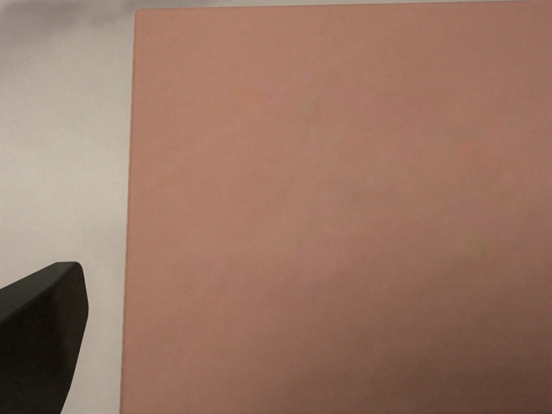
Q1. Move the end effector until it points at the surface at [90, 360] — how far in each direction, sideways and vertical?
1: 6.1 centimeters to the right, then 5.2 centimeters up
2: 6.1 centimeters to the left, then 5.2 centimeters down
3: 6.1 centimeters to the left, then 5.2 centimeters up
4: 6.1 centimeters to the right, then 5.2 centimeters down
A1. 2

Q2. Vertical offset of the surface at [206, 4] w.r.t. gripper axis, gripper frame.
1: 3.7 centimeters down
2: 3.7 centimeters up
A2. 2

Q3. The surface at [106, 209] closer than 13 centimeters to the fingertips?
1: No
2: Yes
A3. 2

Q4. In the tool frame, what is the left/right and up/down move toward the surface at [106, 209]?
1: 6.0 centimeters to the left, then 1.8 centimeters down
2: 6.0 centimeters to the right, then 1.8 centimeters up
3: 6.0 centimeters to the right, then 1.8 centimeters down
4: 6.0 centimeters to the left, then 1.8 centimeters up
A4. 1

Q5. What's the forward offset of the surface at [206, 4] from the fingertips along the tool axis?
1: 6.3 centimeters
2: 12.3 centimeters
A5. 2

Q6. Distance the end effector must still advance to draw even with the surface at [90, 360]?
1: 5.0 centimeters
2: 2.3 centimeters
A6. 1

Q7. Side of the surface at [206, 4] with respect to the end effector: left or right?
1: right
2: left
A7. 2

